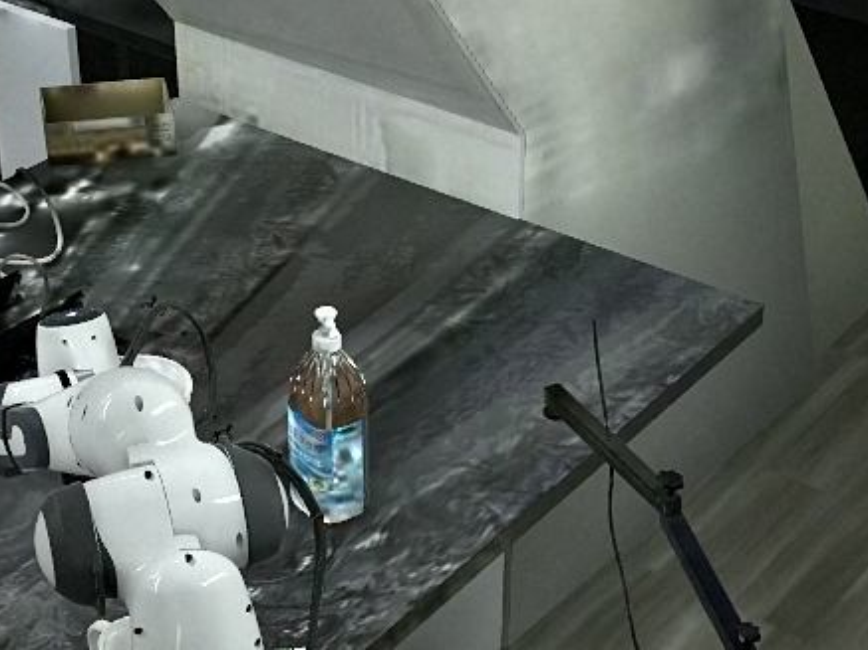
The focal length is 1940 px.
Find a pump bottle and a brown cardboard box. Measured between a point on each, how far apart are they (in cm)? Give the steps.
Pump bottle: pixel (338, 390), depth ≈ 252.9 cm
Brown cardboard box: pixel (92, 138), depth ≈ 349.6 cm
Offset in the image plane ≈ 68.5 cm
Depth offset = 349.6 - 252.9 = 96.7 cm
Total distance = √(offset in the image plane² + depth offset²) = √(68.5² + 96.7²) = 118.5 cm
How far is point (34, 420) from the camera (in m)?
1.852
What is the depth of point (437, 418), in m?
2.852
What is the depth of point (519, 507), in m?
2.670
